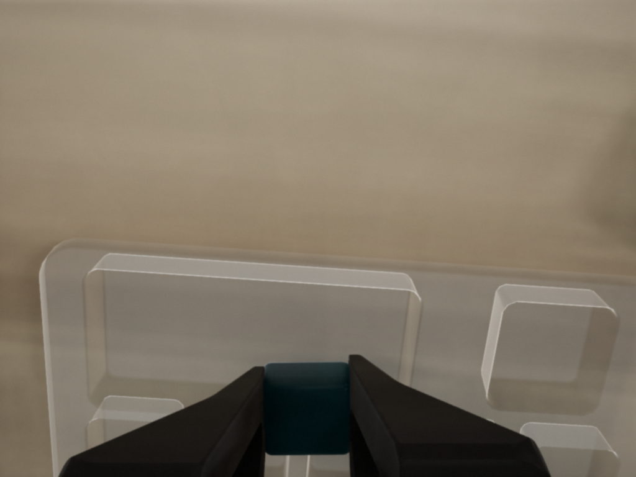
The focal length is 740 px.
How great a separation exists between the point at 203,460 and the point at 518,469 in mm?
41

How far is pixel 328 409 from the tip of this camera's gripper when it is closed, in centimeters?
1.2

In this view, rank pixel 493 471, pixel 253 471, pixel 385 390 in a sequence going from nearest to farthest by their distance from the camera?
1. pixel 493 471
2. pixel 385 390
3. pixel 253 471

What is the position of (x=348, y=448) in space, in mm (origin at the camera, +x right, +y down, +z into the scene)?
(7, 48, 169)

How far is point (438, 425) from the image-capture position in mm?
106

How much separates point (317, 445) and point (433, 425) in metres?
0.068

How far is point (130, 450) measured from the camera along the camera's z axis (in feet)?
0.340

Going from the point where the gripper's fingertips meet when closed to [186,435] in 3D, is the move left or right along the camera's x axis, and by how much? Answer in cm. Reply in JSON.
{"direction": "left", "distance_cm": 1.7}

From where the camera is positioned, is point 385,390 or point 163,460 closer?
point 163,460

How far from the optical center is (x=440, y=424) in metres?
0.107

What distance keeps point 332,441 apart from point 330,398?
0.012 meters

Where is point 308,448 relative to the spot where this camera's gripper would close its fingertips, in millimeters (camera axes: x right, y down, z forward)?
(0, 13, -6)

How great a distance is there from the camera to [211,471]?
104mm

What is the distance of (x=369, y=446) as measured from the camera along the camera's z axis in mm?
126

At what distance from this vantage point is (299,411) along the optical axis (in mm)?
165

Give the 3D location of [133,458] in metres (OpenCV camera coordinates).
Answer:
(-0.025, 0.030, 0.100)

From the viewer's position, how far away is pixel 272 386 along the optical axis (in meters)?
0.163

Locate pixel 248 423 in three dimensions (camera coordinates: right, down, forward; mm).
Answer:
(-13, 34, 139)

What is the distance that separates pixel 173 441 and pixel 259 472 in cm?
5.4

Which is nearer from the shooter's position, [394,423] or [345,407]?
[394,423]

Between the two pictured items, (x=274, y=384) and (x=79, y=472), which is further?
(x=274, y=384)

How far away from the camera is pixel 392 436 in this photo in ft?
0.331

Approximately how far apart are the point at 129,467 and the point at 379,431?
3.7cm

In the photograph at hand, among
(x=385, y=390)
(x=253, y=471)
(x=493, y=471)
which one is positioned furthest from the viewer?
(x=253, y=471)

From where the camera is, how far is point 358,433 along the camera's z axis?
6.28 inches
